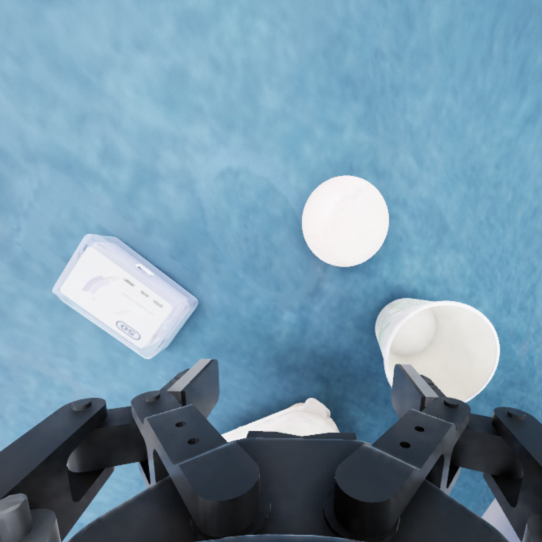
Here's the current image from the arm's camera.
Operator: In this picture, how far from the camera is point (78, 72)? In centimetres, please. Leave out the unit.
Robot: 27.9
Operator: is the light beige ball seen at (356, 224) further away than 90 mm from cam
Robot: yep
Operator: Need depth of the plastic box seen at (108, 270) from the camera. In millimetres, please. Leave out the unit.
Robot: 252
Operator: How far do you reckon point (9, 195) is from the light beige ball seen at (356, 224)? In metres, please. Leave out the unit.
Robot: 0.277
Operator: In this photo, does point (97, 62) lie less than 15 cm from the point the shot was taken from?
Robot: nope
